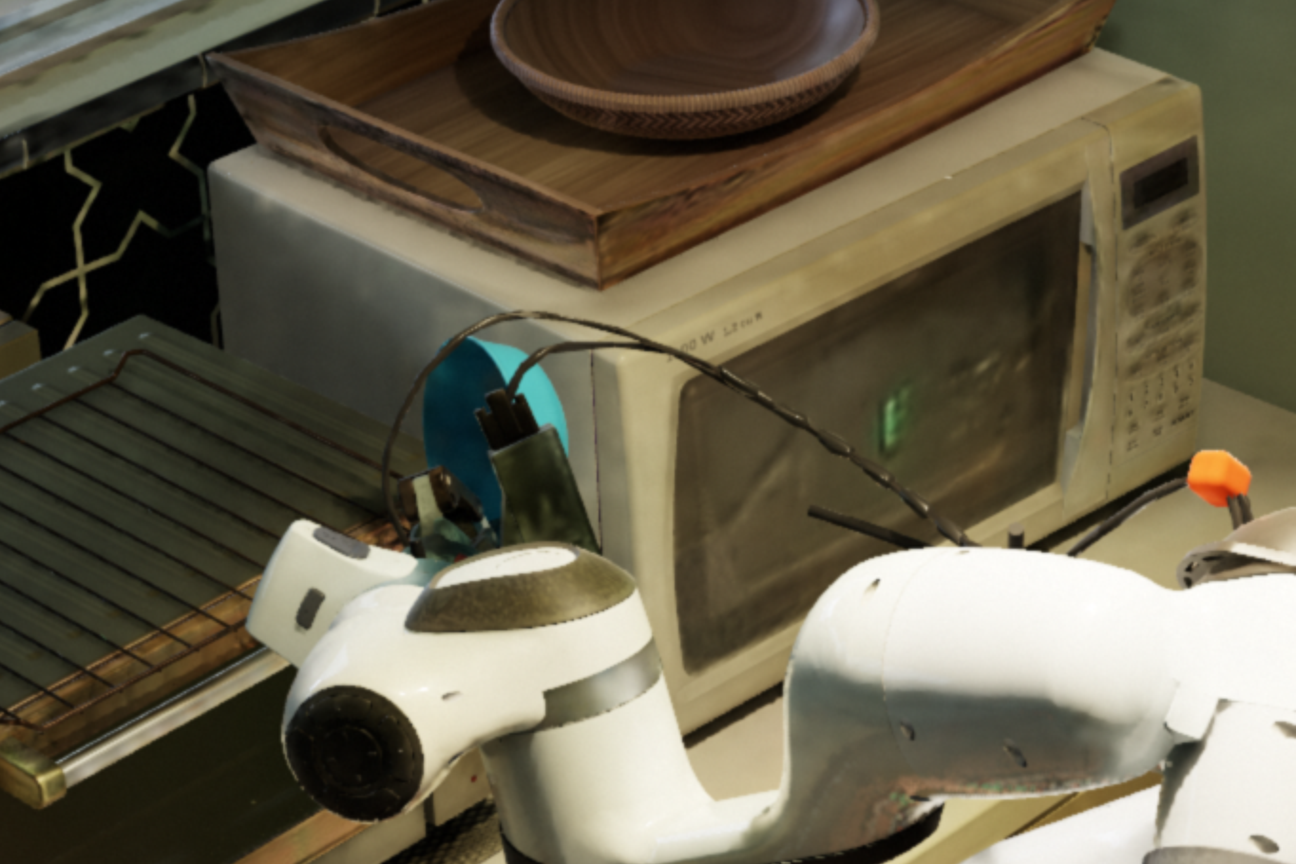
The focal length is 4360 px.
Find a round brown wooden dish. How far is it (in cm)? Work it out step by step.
Pixel: (700, 67)
Edge pixels: (492, 39), (873, 39)
Apparent size = 873 - 492 = 381 px
Physical size: about 24.5 cm
Depth = focal length * physical size / apparent size = 4360 * 24.5 / 381 = 280.4 cm
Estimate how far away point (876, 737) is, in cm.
188.3
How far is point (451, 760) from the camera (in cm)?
205.0
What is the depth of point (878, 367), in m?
2.707
